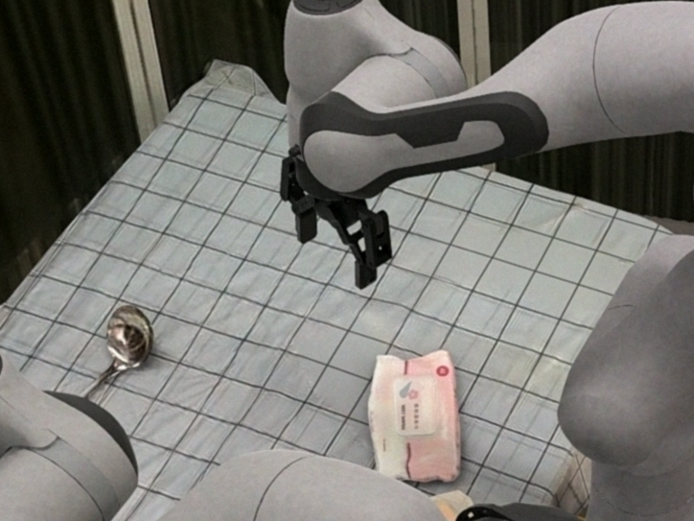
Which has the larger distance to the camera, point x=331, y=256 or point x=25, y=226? point x=25, y=226
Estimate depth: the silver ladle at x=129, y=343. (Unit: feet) 7.8 feet
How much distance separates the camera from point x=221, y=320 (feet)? 7.9 feet
